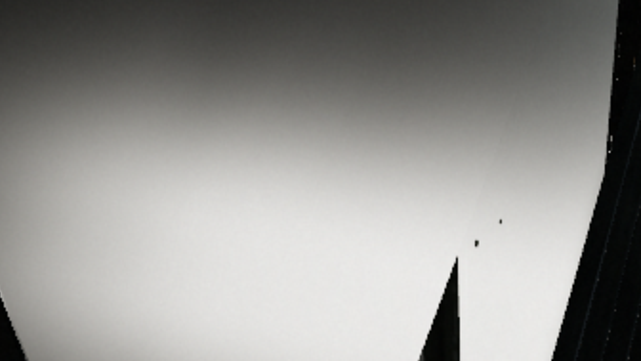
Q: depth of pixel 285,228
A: 23.9 centimeters
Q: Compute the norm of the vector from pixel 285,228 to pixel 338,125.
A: 3.0 centimeters
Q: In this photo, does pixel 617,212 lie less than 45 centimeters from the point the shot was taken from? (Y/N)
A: N
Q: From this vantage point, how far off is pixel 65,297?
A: 16.4 centimeters
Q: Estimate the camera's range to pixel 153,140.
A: 18.0 centimeters
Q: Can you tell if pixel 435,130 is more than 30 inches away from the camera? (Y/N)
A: N
